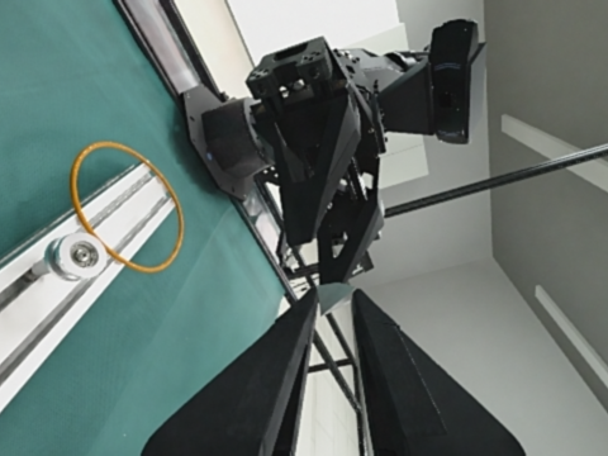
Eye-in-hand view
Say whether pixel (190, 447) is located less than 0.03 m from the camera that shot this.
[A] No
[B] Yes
[A] No
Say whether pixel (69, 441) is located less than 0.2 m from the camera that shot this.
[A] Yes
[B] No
[B] No
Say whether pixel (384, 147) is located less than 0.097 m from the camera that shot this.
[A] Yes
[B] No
[B] No
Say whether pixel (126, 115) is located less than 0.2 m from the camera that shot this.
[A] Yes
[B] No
[B] No
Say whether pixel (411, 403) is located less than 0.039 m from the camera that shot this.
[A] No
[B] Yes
[A] No
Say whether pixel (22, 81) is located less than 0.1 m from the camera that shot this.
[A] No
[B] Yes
[A] No
